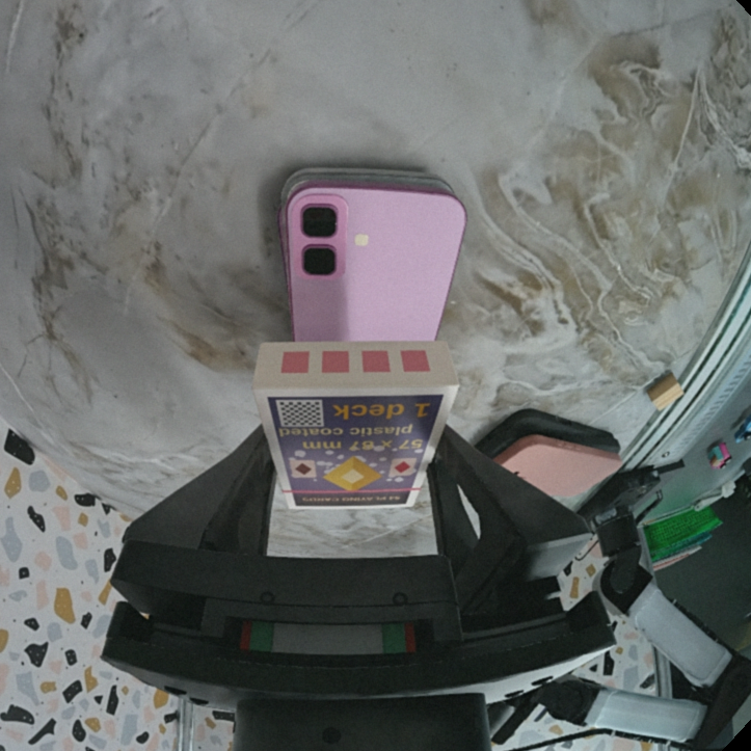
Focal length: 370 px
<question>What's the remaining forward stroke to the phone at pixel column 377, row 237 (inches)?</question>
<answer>Along where the gripper points, the separation between its tips and the phone at pixel column 377, row 237 is 1.5 inches.</answer>
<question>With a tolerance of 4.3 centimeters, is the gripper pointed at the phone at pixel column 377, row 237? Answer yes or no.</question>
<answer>No</answer>
